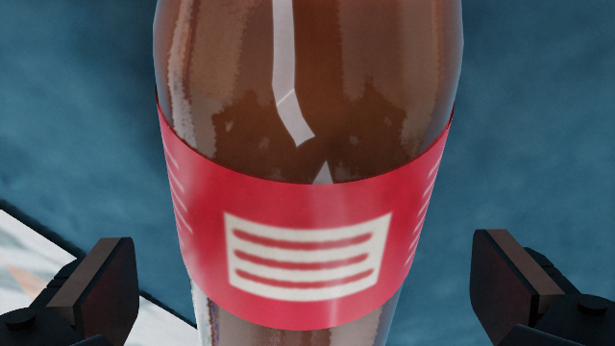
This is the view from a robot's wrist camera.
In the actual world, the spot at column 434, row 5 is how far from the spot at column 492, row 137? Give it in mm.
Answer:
89 mm
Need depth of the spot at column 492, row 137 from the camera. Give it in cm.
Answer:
17.0 cm
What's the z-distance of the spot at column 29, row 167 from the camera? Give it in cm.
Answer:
17.1 cm
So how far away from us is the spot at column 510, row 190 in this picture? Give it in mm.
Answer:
185 mm
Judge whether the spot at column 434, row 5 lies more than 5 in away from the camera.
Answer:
No
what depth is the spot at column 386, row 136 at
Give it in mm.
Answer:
95 mm
